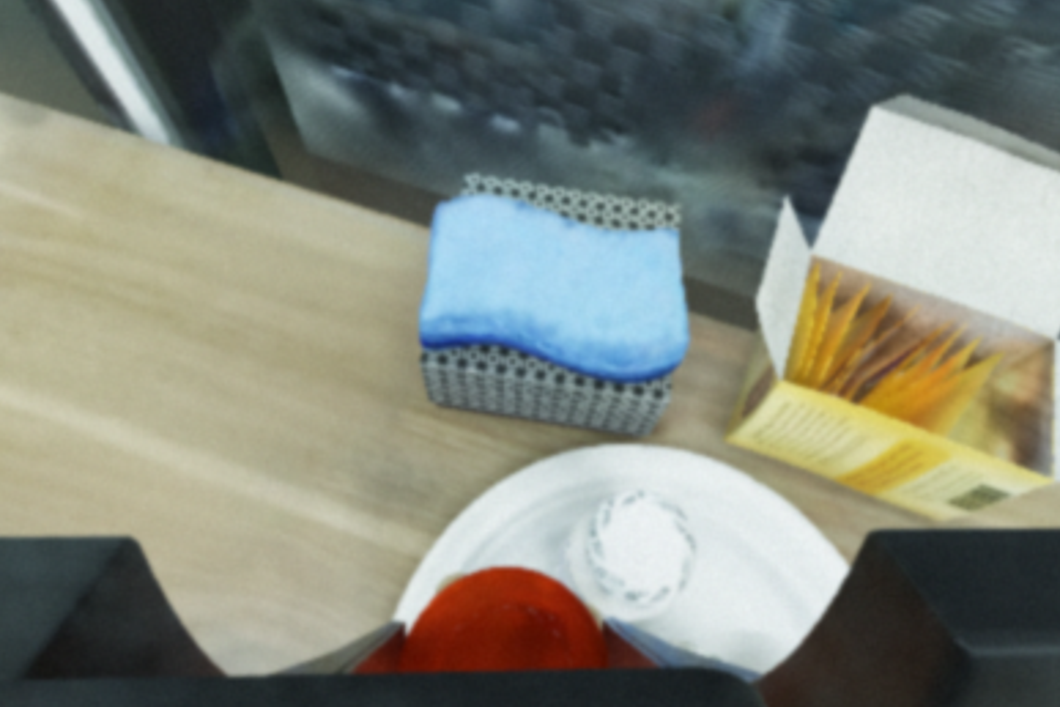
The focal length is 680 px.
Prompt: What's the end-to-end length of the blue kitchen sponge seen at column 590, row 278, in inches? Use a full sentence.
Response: The estimated length of the blue kitchen sponge seen at column 590, row 278 is 4.3 inches.

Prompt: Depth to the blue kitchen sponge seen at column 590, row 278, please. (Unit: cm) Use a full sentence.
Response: The blue kitchen sponge seen at column 590, row 278 is at a depth of 29.2 centimeters.

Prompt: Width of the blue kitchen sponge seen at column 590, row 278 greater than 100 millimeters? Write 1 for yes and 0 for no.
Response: 0

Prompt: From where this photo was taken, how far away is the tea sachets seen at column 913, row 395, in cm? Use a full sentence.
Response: Measured from the camera, the tea sachets seen at column 913, row 395 is 29.9 centimeters away.

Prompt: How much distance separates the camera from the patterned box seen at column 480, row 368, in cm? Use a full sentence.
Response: Seen from the camera, the patterned box seen at column 480, row 368 lies at a depth of 29.4 centimeters.

